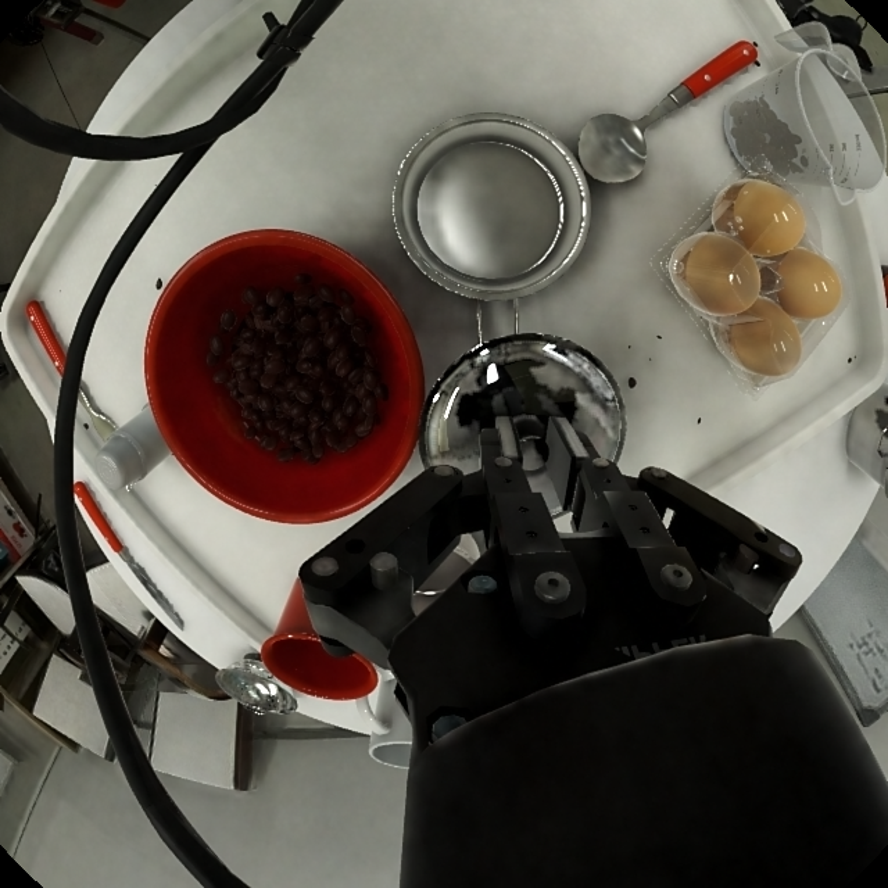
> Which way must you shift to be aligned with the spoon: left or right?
Right.
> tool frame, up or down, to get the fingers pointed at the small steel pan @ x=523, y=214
Up.
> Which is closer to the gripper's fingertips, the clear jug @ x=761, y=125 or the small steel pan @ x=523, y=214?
The small steel pan.
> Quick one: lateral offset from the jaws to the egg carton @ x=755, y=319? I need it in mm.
Right by 121 mm.
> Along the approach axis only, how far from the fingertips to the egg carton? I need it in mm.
~22 mm.
